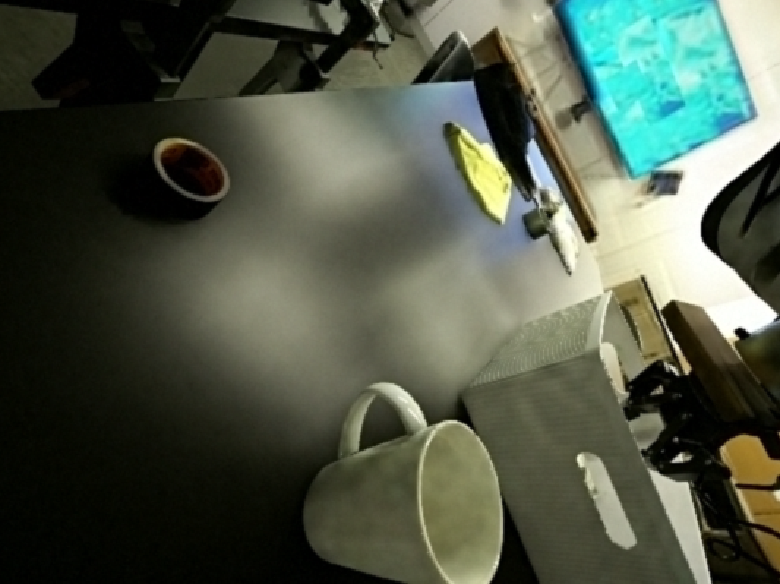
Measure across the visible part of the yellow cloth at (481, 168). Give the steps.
Real span ≈ 24.3 cm
Edge pixels: (458, 125), (506, 213)
Apparent span = √((506 − 458)² + (213 − 125)²) = 100 px
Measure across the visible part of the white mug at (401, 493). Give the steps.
Real span ≈ 11.1 cm
Edge pixels: (337, 461), (501, 543)
Apparent span = √((501 − 337)² + (543 − 461)²) = 183 px
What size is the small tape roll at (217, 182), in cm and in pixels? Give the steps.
Real span ≈ 5.2 cm
Edge pixels: (160, 210), (206, 149)
Apparent span = √((206 − 160)² + (210 − 149)²) = 76 px
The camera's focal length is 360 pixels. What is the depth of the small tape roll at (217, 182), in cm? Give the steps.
Depth = focal length × real span ÷ apparent span = 360 × 5.2 ÷ 76 = 24.6 cm
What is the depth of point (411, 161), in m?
0.575
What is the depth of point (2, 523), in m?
0.140
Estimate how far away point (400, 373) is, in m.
0.361
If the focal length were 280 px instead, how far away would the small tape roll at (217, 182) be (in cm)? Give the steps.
Depth = focal length × real span ÷ apparent span = 280 × 5.2 ÷ 76 = 19.2 cm
